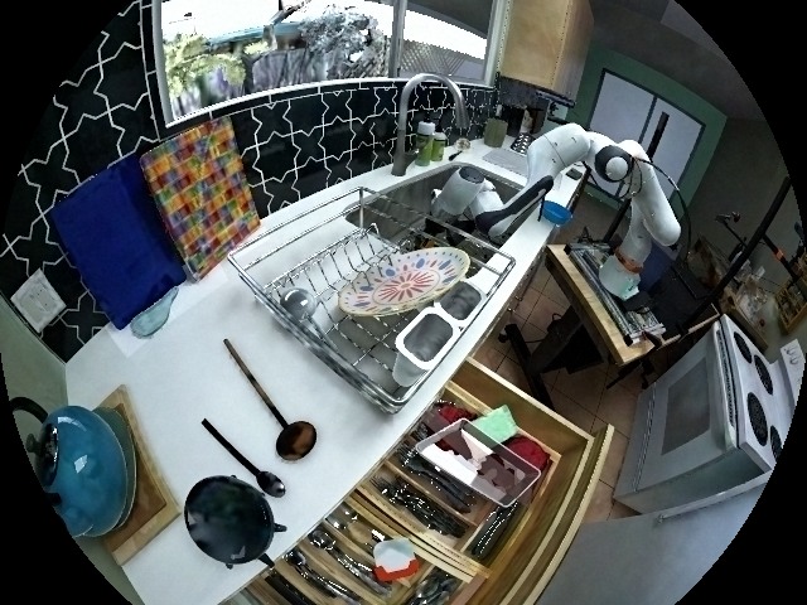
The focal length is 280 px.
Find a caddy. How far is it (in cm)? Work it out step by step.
Location: (431, 337)
Opposite edges: (392, 374), (479, 288)
Size in pixels = √((479 − 392)² + (374 − 288)²) = 122 px
Real size ≈ 17.3 cm
Distance = focal length × real size / size in pixels = 280 × 17.3 / 122 = 39.7 cm
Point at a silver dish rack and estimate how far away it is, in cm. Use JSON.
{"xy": [336, 358], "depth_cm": 30.4}
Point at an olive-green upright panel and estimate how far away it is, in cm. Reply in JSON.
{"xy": [493, 129], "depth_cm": 127.6}
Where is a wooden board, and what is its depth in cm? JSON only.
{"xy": [169, 517], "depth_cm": 21.2}
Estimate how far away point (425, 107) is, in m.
0.952
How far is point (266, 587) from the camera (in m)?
0.276
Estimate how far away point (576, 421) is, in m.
1.280
